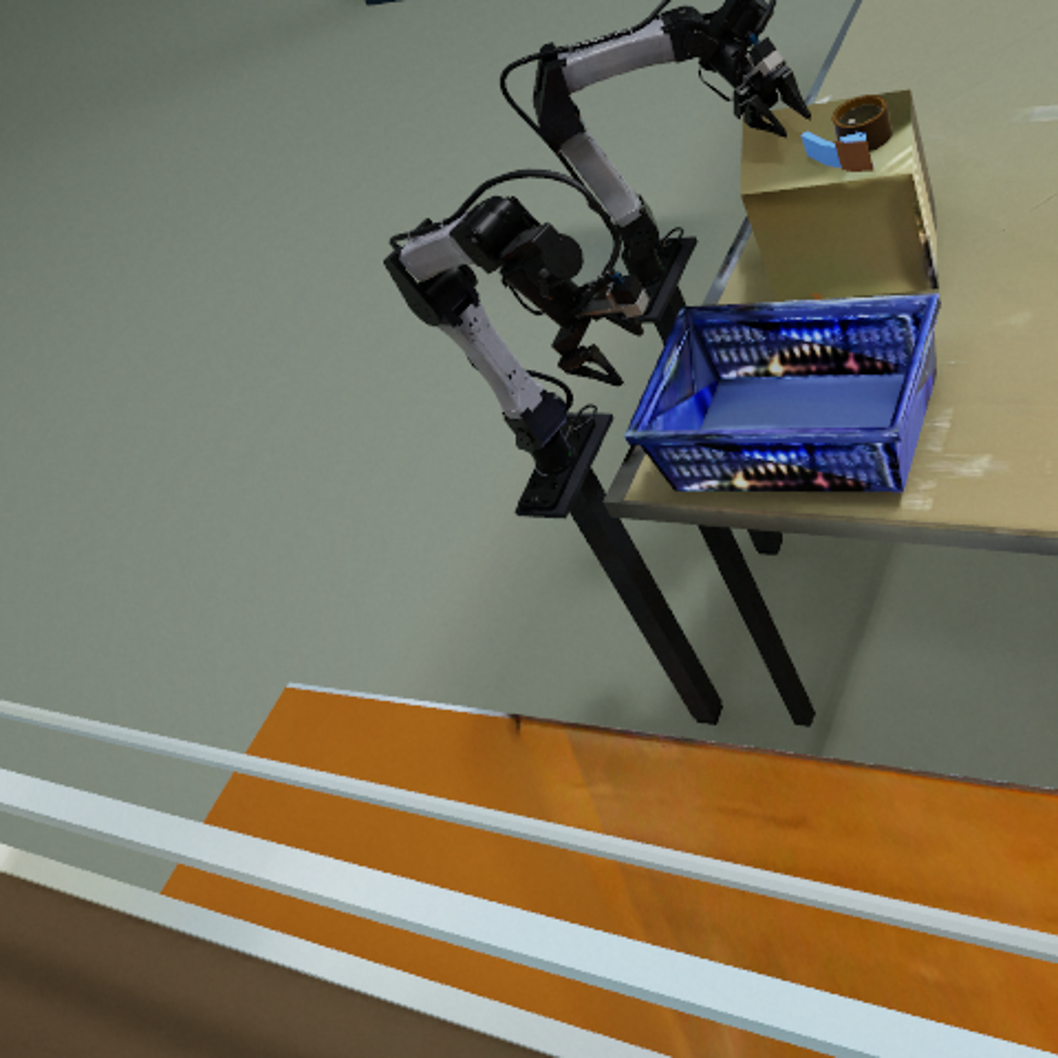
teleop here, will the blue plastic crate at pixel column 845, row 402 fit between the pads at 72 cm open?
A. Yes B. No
A.
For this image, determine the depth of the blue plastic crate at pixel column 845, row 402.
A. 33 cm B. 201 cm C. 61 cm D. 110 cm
B.
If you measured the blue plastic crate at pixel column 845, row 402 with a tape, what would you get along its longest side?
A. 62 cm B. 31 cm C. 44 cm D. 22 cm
C.
